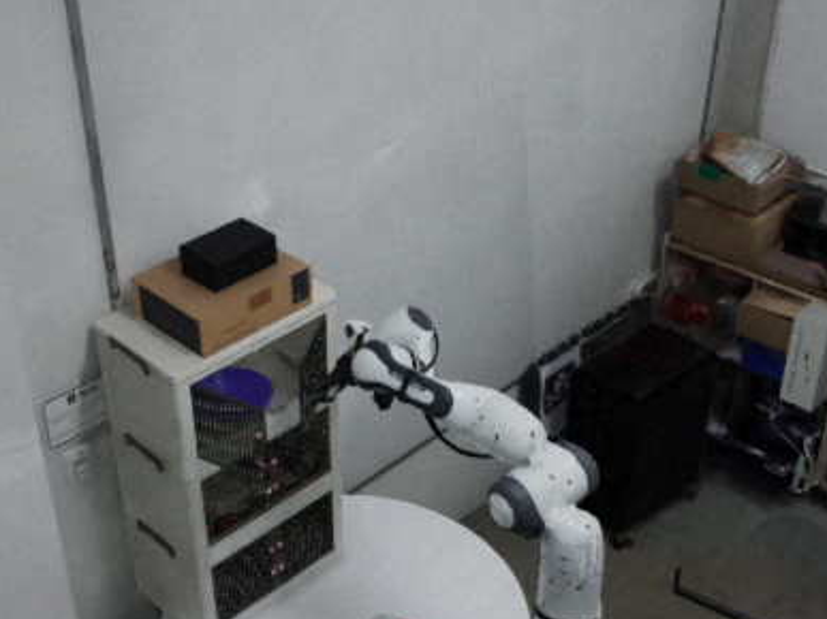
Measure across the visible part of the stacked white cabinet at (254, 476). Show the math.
Actual size ≈ 53.6 cm
Endpoints: (121, 495), (339, 465)
Apparent size = sqrt((339 - 121)^2 + (495 - 465)^2) = 220 px
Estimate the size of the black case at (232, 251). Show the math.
Actual size ≈ 20.5 cm
Endpoints: (186, 275), (271, 232)
Apparent size = sqrt((271 - 186)^2 + (275 - 232)^2) = 95 px
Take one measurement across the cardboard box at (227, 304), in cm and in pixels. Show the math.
Actual size ≈ 39.0 cm
Endpoints: (135, 308), (311, 301)
Apparent size = sqrt((311 - 135)^2 + (308 - 301)^2) = 176 px
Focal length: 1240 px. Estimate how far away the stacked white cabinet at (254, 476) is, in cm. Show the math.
Distance = focal length * actual size / apparent size = 1240 * 53.6 / 220 = 302.1 cm
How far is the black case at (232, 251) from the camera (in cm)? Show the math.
Distance = focal length * actual size / apparent size = 1240 * 20.5 / 95 = 267.6 cm
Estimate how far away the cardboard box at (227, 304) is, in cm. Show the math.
Distance = focal length * actual size / apparent size = 1240 * 39.0 / 176 = 274.8 cm
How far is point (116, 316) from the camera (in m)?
2.744
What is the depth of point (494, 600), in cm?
308.4
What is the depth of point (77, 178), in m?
2.573
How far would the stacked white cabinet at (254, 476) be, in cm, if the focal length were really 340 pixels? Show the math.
Distance = focal length * actual size / apparent size = 340 * 53.6 / 220 = 82.8 cm
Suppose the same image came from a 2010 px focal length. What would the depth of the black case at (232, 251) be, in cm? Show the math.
Distance = focal length * actual size / apparent size = 2010 * 20.5 / 95 = 433.7 cm
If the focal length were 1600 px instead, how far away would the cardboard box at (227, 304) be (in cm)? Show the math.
Distance = focal length * actual size / apparent size = 1600 * 39.0 / 176 = 354.5 cm
